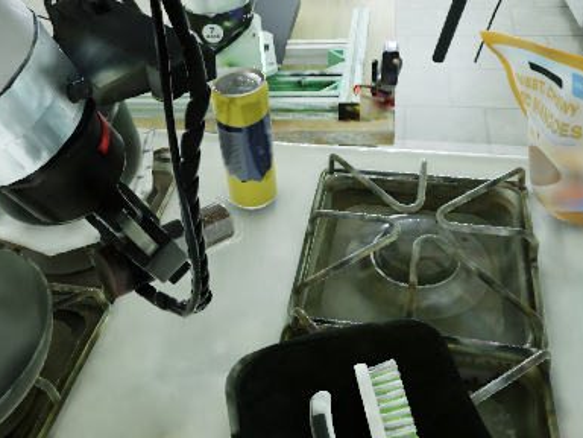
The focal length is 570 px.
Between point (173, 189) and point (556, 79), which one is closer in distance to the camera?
point (556, 79)

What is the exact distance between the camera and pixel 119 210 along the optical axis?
35.3 cm

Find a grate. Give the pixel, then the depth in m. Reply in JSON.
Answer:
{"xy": [100, 327], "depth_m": 0.528}

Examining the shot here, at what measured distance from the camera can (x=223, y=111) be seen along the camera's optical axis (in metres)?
0.549

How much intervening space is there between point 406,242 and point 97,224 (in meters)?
0.321

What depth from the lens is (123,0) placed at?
121.9 cm

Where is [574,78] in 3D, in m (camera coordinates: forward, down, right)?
(0.480, -0.113, 0.228)

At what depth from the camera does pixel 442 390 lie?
0.421 m

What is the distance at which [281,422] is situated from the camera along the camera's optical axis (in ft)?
1.341

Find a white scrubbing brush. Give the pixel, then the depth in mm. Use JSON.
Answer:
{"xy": [378, 409], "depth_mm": 378}

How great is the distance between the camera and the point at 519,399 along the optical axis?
0.479m

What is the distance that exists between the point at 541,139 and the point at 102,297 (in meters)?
0.436

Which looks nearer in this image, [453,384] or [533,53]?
[453,384]

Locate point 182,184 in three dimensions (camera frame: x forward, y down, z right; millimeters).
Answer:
(300, -18, -57)

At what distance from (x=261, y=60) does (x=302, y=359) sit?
74.5 centimetres

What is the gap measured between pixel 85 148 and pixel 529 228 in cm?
44.1

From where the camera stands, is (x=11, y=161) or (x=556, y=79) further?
(x=556, y=79)

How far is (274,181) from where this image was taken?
0.626m

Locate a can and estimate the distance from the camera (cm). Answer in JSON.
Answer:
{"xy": [234, 122], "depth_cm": 55.3}

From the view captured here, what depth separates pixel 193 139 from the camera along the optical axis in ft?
0.945
